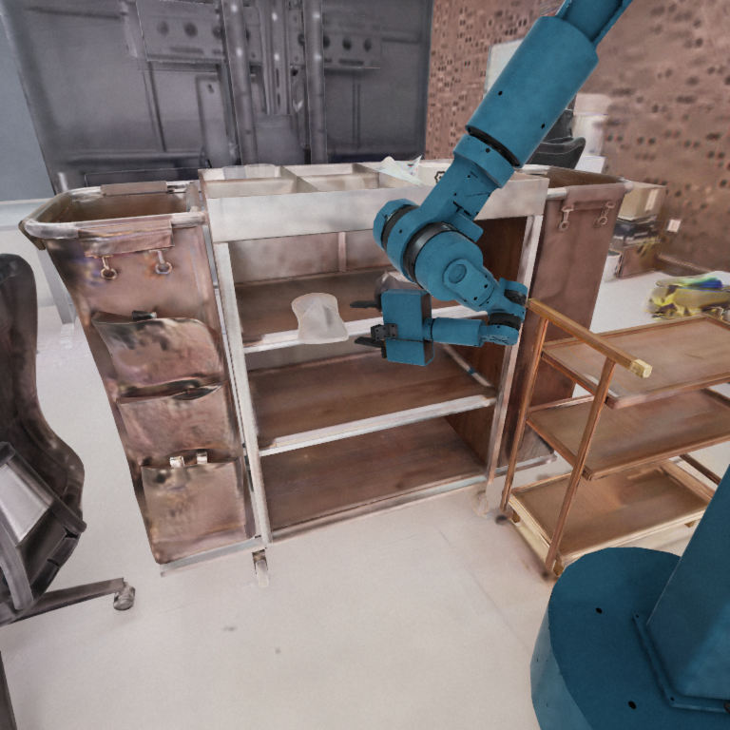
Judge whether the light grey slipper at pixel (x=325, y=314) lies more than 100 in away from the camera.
no
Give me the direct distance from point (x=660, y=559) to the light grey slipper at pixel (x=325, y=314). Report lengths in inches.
40.2 in
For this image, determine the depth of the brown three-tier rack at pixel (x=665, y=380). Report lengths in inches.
45.0 in
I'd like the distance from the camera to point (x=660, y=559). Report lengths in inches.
45.0 in
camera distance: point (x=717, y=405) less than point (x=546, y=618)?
no
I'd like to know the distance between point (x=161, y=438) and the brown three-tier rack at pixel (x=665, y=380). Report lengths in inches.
48.4 in
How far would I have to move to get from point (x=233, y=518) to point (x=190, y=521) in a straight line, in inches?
4.5 in
